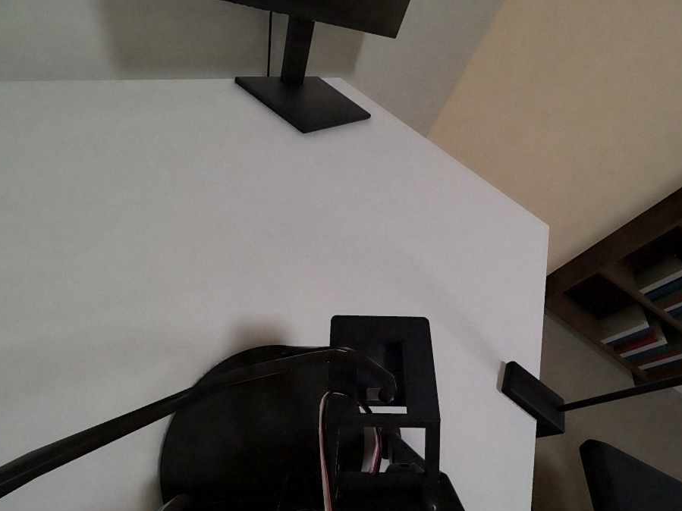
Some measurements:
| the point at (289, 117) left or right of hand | Left |
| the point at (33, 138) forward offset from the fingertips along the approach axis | 3.9 centimeters |
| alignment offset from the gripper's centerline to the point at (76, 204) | 22.6 centimeters left, 17.2 centimeters up |
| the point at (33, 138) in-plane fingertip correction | 28.5 centimeters left, 23.5 centimeters up |
